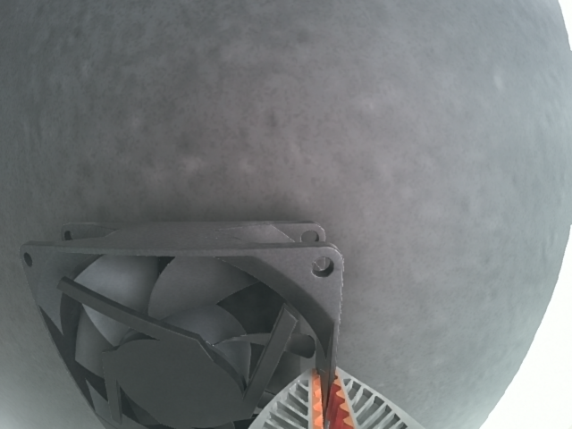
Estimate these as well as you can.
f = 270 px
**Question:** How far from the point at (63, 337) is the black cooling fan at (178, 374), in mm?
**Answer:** They're about 48 millimeters apart.

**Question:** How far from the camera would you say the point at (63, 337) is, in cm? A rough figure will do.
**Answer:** It's roughly 6 centimeters from the lens.

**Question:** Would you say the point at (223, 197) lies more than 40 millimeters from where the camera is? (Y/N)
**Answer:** Y

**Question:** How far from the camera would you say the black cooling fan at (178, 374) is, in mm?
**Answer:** The black cooling fan at (178, 374) sits about 60 millimeters away.

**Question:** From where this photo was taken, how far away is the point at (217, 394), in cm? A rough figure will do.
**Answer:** The point at (217, 394) sits about 6 centimeters away.

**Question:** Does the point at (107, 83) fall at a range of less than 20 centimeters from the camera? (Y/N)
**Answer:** Y

